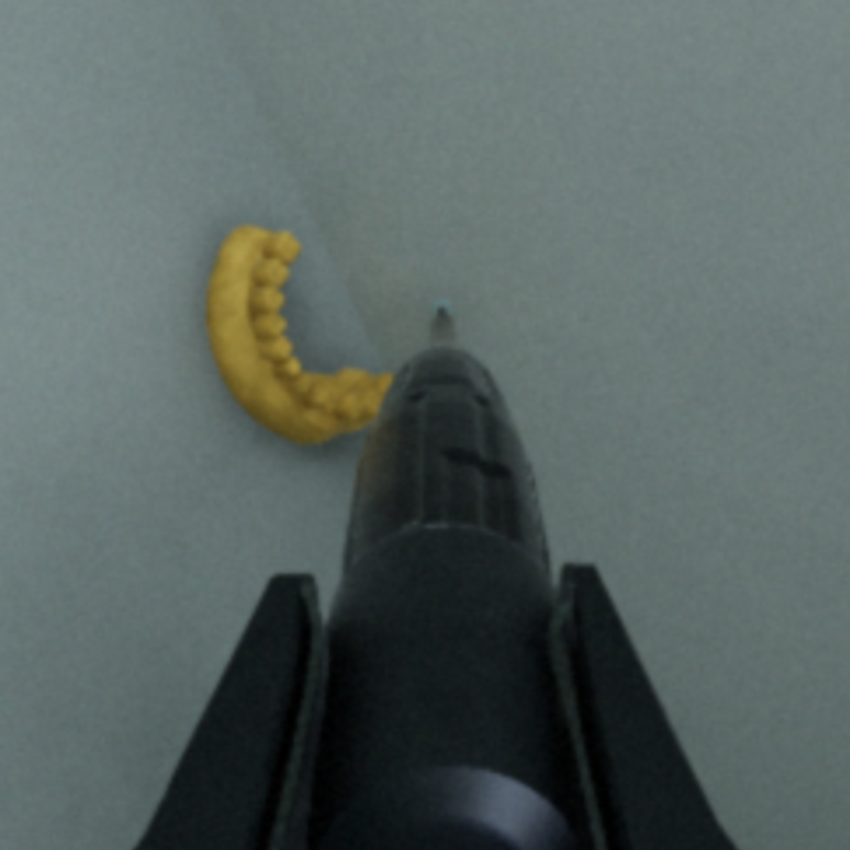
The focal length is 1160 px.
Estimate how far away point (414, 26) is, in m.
0.276
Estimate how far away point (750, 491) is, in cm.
28.0
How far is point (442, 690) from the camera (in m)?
0.098
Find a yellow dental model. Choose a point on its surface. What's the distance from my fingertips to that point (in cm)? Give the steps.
Where the fingertips would meet: at (444, 624), depth ~ 12.1 cm
Yellow dental model: at (250, 323), depth ~ 28.3 cm
Ahead = object depth - fingertip depth = 28.3 - 12.1 = 16.2 cm
Right of the fingertips ~ -4.8 cm
Down from the fingertips ~ -2.5 cm
Total distance = sqrt(ahead**2 + right**2 + down**2) = sqrt(16.2**2 + (-4.8)**2 + (-2.5)**2) = 17.1 cm
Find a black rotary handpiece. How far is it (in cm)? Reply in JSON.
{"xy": [445, 708], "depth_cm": 9.5}
